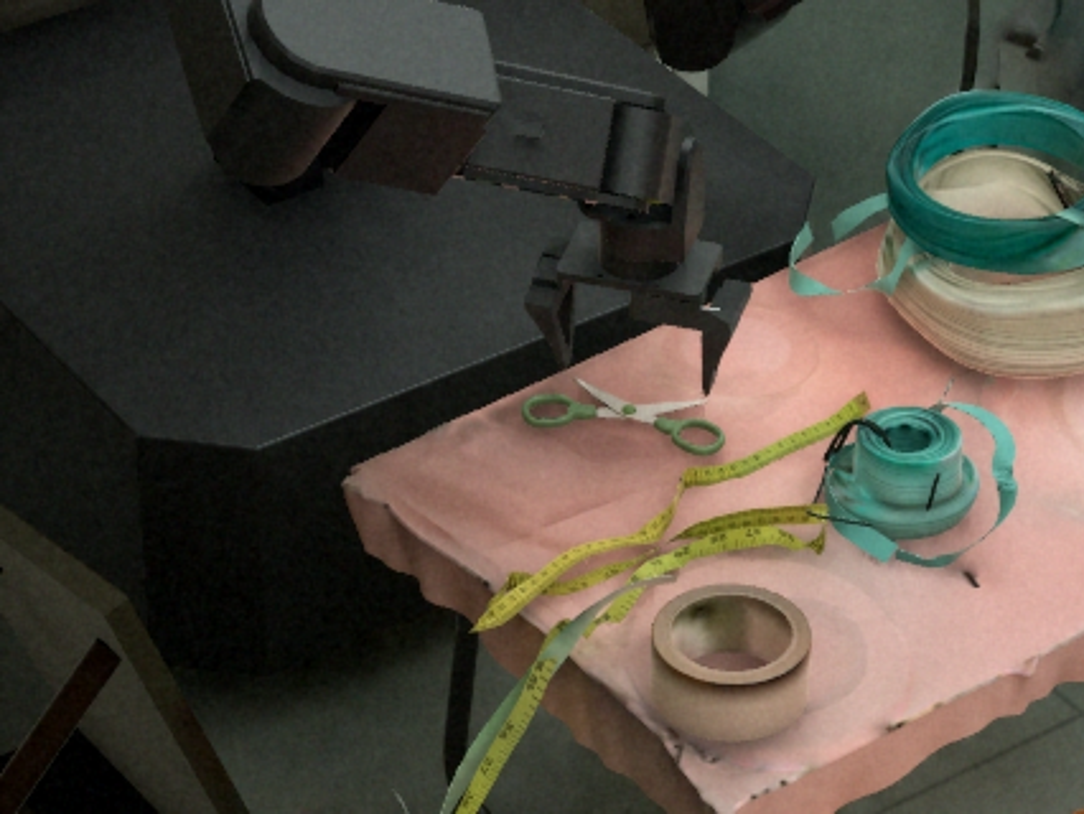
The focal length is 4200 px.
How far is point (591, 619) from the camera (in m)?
2.712
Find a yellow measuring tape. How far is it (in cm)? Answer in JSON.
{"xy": [533, 586], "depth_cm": 274.5}
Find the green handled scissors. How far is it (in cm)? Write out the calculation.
Location: (614, 403)
Edge pixels: (529, 397), (722, 431)
Apparent size = sqrt((722 - 529)**2 + (431 - 397)**2) = 196 px
Physical size ~ 13.8 cm
Depth = focal length * physical size / apparent size = 4200 * 13.8 / 196 = 295.7 cm
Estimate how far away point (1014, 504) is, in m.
2.774
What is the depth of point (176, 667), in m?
3.162
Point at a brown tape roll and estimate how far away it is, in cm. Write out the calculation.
Location: (708, 611)
Edge pixels: (651, 661), (811, 661)
Apparent size = 811 - 651 = 160 px
Physical size ~ 10.1 cm
Depth = focal length * physical size / apparent size = 4200 * 10.1 / 160 = 265.1 cm
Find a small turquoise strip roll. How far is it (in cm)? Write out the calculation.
Location: (876, 476)
Edge pixels: (857, 544), (940, 412)
Apparent size = sqrt((940 - 857)**2 + (544 - 412)**2) = 156 px
Physical size ~ 10.8 cm
Depth = focal length * physical size / apparent size = 4200 * 10.8 / 156 = 290.8 cm
